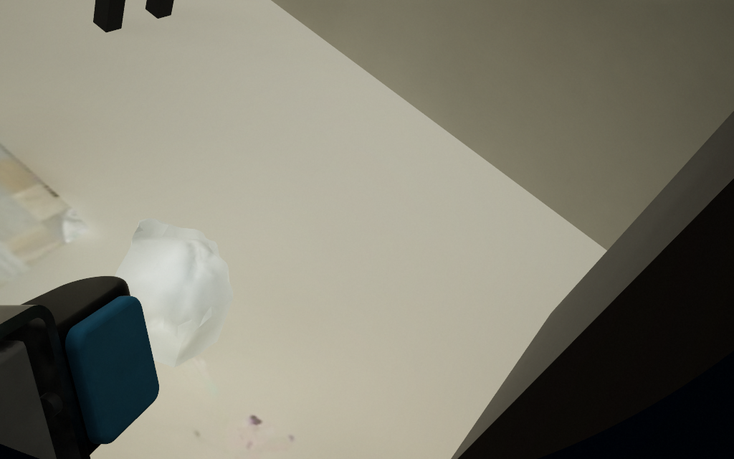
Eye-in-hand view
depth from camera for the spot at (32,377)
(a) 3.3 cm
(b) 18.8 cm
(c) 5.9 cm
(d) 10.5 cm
(d)

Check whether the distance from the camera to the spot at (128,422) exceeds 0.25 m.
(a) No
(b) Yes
(a)

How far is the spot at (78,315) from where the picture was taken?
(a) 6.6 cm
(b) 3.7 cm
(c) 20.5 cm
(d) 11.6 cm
(d)

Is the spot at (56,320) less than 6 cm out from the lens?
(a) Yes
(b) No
(b)

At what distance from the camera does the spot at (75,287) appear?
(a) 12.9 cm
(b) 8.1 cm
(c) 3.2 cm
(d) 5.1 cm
(a)

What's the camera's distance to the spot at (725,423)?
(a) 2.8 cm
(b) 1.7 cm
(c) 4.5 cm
(b)

